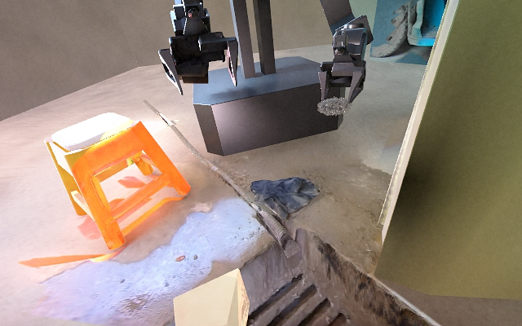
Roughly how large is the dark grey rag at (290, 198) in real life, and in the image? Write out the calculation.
True size ≈ 18.2 cm
Opposite edges: (256, 202), (316, 196)
Size in the image = sqrt((316 - 256)^2 + (202 - 196)^2) = 60 px
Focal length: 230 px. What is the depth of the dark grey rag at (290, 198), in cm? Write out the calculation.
Distance from the camera = focal length * true size / size in the image = 230 * 18.2 / 60 = 69.8 cm
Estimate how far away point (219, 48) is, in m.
0.44
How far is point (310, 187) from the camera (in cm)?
70.8
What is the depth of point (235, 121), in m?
0.82
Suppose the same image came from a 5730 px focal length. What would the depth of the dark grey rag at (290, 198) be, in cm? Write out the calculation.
Distance from the camera = focal length * true size / size in the image = 5730 * 18.2 / 60 = 1738.1 cm
